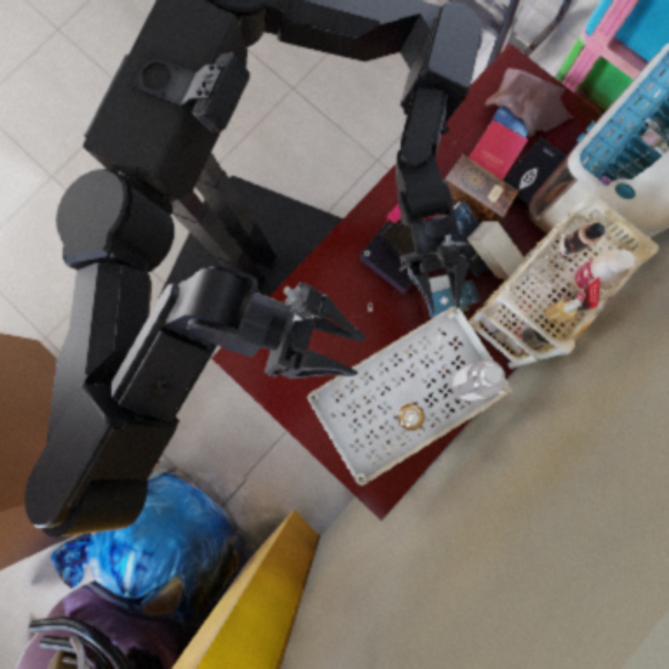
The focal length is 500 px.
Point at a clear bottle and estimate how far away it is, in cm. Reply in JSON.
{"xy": [466, 385], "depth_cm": 86.9}
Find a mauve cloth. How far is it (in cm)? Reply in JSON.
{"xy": [527, 89], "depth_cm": 130.3}
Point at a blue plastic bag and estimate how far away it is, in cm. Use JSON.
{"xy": [178, 542], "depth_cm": 152.9}
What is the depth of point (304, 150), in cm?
215.2
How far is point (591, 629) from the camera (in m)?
0.368
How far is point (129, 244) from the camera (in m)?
0.676
